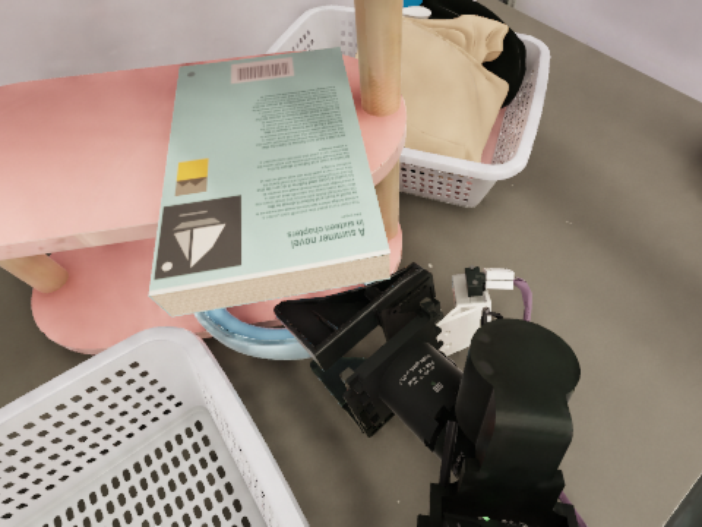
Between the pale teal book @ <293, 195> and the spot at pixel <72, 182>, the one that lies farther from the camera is the spot at pixel <72, 182>.
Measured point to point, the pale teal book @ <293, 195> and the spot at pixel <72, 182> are seventeen centimetres apart.
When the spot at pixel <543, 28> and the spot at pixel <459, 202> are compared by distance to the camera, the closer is the spot at pixel <459, 202>.
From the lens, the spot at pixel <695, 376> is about thirty-seven centimetres away.
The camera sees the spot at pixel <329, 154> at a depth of twenty-six centimetres.
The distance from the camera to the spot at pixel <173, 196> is twenty-five centimetres.
